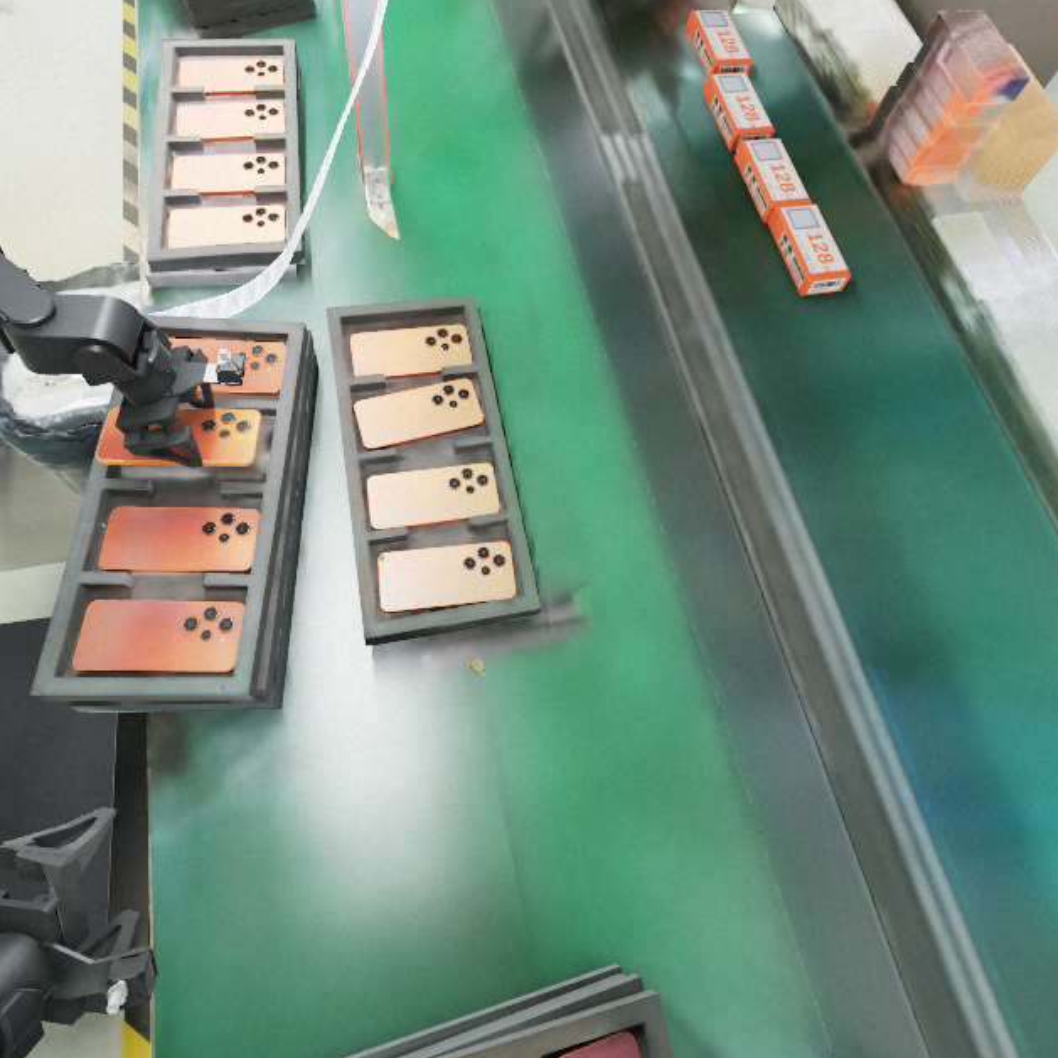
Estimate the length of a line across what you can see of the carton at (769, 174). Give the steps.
Real size ≈ 9.2 cm
Edges: (746, 185), (793, 164)
Apparent size = √((793 - 746)² + (185 - 164)²) = 51 px
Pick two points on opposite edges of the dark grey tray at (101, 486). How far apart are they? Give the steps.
Real size ≈ 23.0 cm
Edges: (82, 497), (281, 527)
Apparent size = √((281 - 82)² + (527 - 497)²) = 201 px
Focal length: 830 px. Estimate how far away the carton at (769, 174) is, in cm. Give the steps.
Distance = focal length · real size / apparent size = 830 · 9.2 / 51 = 149.7 cm
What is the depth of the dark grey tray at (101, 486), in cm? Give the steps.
Distance = focal length · real size / apparent size = 830 · 23.0 / 201 = 95.0 cm
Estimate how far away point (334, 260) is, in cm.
133.8
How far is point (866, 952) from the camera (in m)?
0.97
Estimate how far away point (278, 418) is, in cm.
104.5
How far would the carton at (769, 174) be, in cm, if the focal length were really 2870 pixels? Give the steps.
Distance = focal length · real size / apparent size = 2870 · 9.2 / 51 = 517.7 cm
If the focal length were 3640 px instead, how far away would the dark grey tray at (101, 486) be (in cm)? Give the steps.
Distance = focal length · real size / apparent size = 3640 · 23.0 / 201 = 416.5 cm
